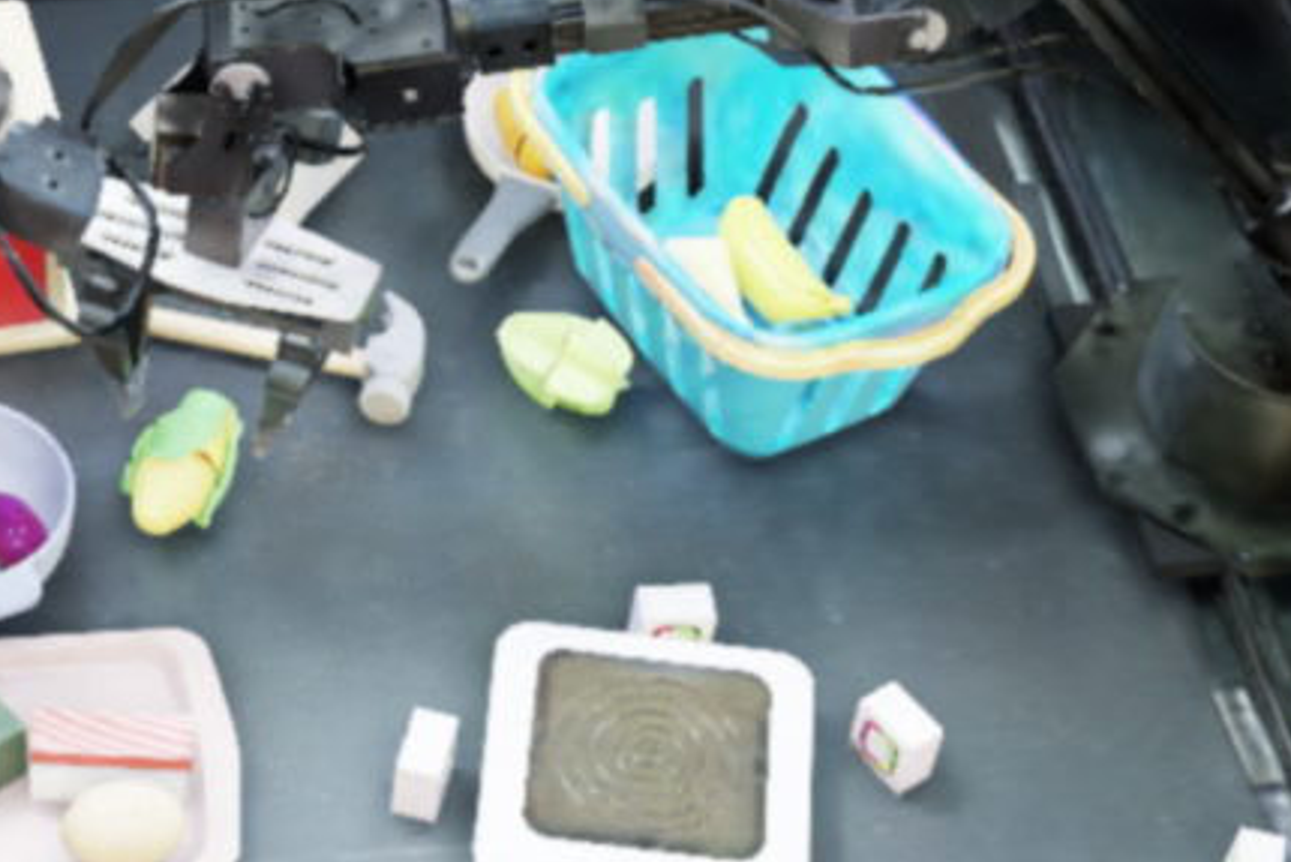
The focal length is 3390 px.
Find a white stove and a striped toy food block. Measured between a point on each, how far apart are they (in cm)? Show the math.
White stove: pixel (674, 764), depth ≈ 159.7 cm
Striped toy food block: pixel (109, 743), depth ≈ 157.3 cm
Difference in the image plane ≈ 26.4 cm
Depth difference = 159.7 - 157.3 = 2.4 cm
Straight-line distance = √(difference in the image plane² + depth difference²) = √(26.4² + 2.4²) = 26.5 cm
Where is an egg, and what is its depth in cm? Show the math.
Position in the image: (121, 830)
Edge pixels: (60, 828), (186, 828)
Size in pixels = 186 - 60 = 126 px
Actual size ≈ 5.7 cm
Distance from the camera = focal length × actual size / size in pixels = 3390 × 5.7 / 126 = 153.4 cm
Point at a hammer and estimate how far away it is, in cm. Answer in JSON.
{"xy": [391, 367], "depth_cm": 175.5}
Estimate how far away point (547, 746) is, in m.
1.597
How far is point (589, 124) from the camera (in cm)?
180.2
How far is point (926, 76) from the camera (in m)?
1.972
